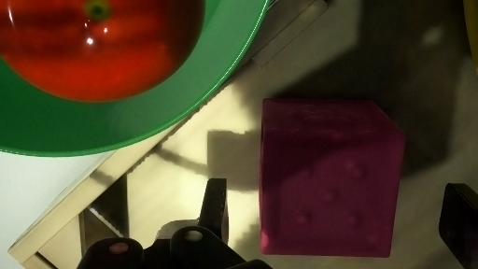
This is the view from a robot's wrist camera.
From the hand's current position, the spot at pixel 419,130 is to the right.
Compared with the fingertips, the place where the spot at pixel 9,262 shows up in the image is lower.
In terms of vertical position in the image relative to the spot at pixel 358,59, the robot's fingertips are further down.
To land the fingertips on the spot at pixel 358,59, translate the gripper 2 centimeters right, 4 centimeters up and 5 centimeters forward.
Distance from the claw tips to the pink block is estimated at 2 centimeters.
